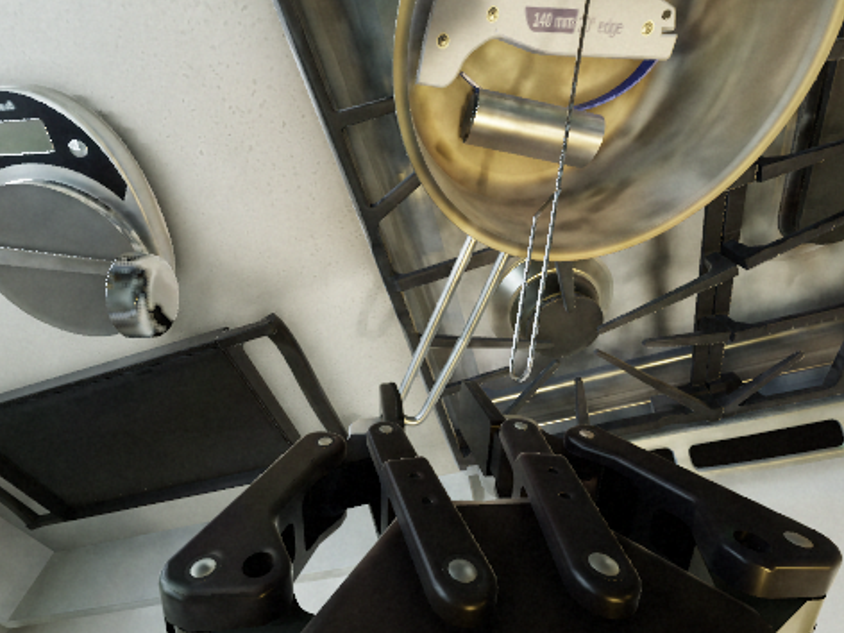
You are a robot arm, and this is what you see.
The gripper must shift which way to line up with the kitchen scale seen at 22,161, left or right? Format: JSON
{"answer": "left"}
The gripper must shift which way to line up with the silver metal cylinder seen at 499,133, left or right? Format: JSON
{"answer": "right"}
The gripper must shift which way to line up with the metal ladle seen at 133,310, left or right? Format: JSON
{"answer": "left"}
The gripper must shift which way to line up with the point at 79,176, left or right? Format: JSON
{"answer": "left"}
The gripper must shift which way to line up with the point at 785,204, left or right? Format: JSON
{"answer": "right"}
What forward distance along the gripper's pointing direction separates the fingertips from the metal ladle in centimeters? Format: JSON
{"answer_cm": 13.6}
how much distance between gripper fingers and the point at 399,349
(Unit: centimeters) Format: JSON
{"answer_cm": 26.2}
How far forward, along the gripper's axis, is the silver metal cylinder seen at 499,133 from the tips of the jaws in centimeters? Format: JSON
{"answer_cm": 10.3}
